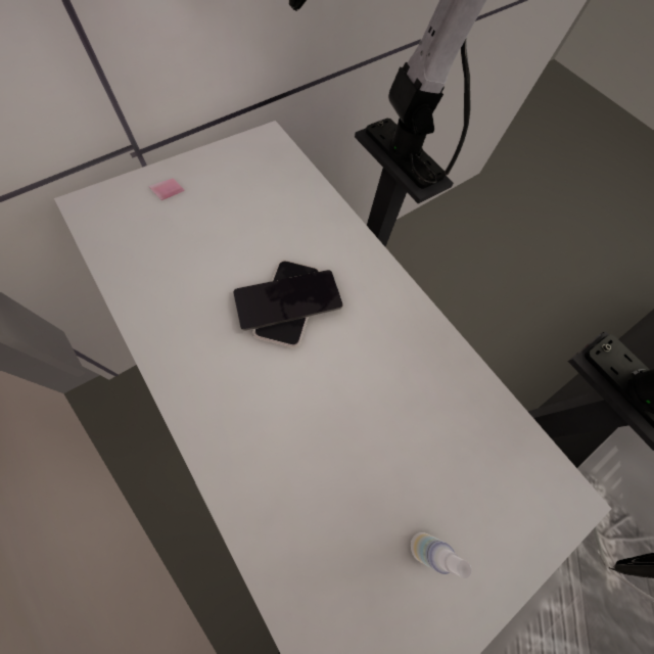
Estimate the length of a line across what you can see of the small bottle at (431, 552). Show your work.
Real span: about 3.3 cm
Opposite edges: (426, 565), (438, 539)
Apparent span = sqrt((438 - 426)^2 + (565 - 539)^2) = 29 px
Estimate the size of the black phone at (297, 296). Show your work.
Real span: about 16.6 cm
Opposite edges: (237, 310), (338, 288)
Apparent span = sqrt((338 - 237)^2 + (310 - 288)^2) = 103 px
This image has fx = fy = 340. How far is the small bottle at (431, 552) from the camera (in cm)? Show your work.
Distance = focal length * real span / apparent span = 340 * 3.3 / 29 = 38.7 cm
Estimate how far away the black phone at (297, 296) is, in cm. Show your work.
Distance = focal length * real span / apparent span = 340 * 16.6 / 103 = 54.8 cm
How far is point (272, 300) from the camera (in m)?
0.541
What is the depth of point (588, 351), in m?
0.565
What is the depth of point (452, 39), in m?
0.521
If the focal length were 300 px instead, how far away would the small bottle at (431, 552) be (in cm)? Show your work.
Distance = focal length * real span / apparent span = 300 * 3.3 / 29 = 34.1 cm
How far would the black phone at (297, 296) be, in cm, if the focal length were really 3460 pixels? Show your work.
Distance = focal length * real span / apparent span = 3460 * 16.6 / 103 = 557.6 cm
